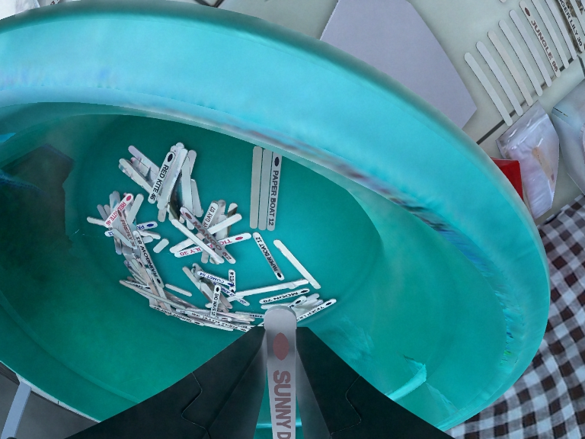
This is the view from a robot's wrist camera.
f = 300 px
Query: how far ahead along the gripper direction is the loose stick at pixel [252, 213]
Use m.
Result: 0.274
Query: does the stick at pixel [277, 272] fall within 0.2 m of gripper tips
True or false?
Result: false
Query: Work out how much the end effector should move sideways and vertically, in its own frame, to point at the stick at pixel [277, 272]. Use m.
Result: left: 0.018, down: 0.145
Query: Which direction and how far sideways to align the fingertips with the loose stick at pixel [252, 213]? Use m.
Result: left: 0.046
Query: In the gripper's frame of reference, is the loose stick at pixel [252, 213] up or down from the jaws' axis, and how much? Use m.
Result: down: 0.046
